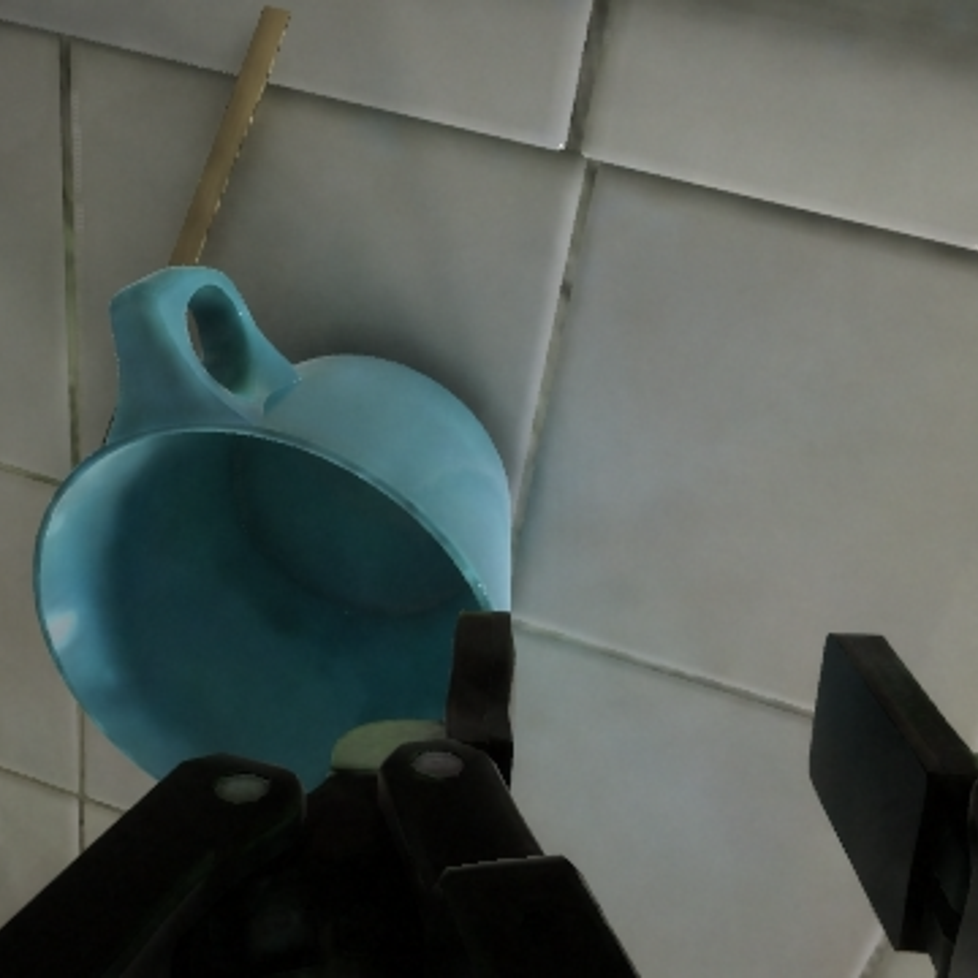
Prompt: Robot, is the spot at [305, 495] under 0.09 m from your finger tips? Return a boolean.
Response: false

Prompt: Is the thin wooden stick seen at [256, 74] within a radius of 0.3 m around the gripper fingertips? Return a boolean.
Response: true

Prompt: lateral/vertical alignment correction for the spot at [789, 971]
Response: 0.058 m to the right; 0.144 m down

Prompt: In the end effector's frame, what displacement reaches the spot at [39, 232]?
Response: 0.125 m to the left; 0.043 m up; 0.132 m forward

Prompt: Distance of the spot at [789, 971] from the lens?
Response: about 0.329 m

